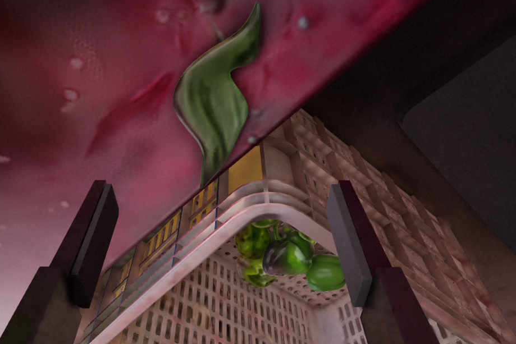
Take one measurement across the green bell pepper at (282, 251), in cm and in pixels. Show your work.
True size: about 8.8 cm
Endpoints: (266, 246), (312, 262)
Apparent size = sqrt((312 - 266)^2 + (262 - 246)^2) = 49 px
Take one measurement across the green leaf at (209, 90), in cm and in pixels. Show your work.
True size: about 3.1 cm
Endpoints: (176, 85), (244, 97)
Apparent size = sqrt((244 - 176)^2 + (97 - 85)^2) = 69 px
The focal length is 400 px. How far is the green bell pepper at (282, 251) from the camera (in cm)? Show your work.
Depth = focal length * true size / apparent size = 400 * 8.8 / 49 = 71.8 cm
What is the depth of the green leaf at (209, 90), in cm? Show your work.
Depth = focal length * true size / apparent size = 400 * 3.1 / 69 = 18.0 cm
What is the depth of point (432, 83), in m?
0.54
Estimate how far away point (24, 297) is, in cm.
10.1
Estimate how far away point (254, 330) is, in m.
0.70
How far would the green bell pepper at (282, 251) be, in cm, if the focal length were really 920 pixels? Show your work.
Depth = focal length * true size / apparent size = 920 * 8.8 / 49 = 165.2 cm
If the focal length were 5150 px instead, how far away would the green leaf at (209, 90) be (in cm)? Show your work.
Depth = focal length * true size / apparent size = 5150 * 3.1 / 69 = 231.4 cm
